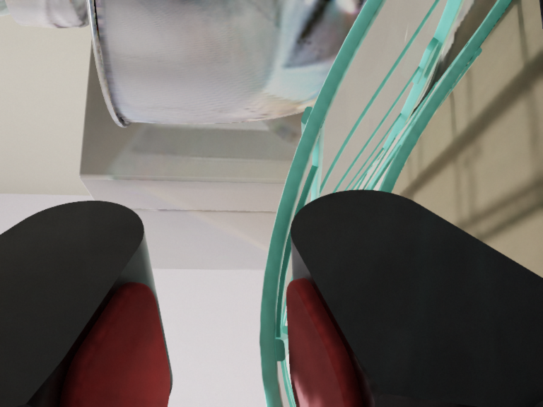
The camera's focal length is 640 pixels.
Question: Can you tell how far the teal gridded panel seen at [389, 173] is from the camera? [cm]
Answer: 15.4cm

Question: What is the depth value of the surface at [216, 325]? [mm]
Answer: 1744mm

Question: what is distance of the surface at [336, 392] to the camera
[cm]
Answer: 8.9cm

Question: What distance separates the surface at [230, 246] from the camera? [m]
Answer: 0.840m

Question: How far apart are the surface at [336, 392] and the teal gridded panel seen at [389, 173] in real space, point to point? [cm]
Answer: 7.6cm

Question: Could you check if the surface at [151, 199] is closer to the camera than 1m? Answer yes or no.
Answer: yes

